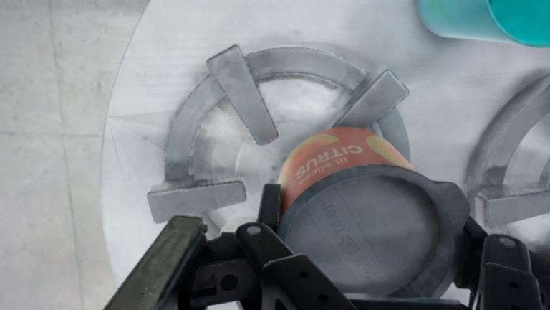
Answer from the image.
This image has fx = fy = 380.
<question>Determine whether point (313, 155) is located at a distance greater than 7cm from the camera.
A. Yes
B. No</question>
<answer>A</answer>
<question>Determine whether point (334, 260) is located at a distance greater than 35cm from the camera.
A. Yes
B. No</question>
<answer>B</answer>
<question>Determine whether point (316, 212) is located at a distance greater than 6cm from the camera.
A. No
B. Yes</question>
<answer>B</answer>
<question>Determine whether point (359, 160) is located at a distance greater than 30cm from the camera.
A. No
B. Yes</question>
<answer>A</answer>
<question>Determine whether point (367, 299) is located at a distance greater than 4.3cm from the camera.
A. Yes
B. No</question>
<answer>A</answer>
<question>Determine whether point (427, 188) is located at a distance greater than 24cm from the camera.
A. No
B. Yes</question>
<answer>A</answer>
